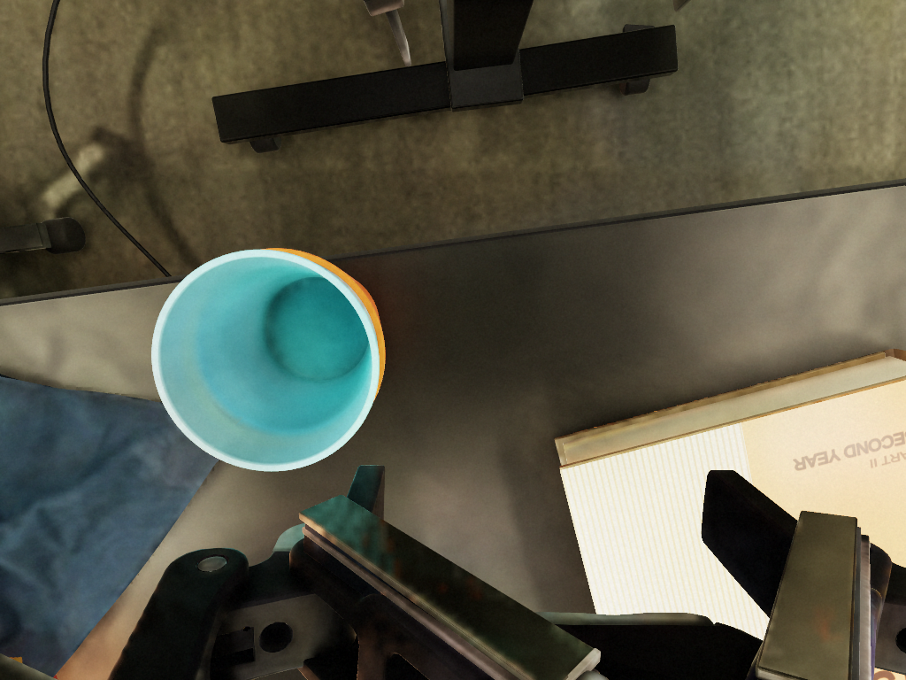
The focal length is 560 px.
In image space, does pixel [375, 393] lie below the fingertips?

No.

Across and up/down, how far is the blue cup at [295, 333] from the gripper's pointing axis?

Left by 9.9 cm and up by 2.5 cm.

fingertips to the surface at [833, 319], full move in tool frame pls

Right by 18.1 cm, up by 2.8 cm and forward by 13.3 cm.

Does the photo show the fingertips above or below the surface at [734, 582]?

Above.

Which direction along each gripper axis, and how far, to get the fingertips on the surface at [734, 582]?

Right by 11.7 cm, down by 9.6 cm and forward by 9.0 cm.

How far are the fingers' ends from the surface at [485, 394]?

13.6 cm.

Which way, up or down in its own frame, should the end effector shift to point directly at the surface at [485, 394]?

Down.

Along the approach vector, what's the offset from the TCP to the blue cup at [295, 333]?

11.4 cm.

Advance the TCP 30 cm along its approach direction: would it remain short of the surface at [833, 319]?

No.

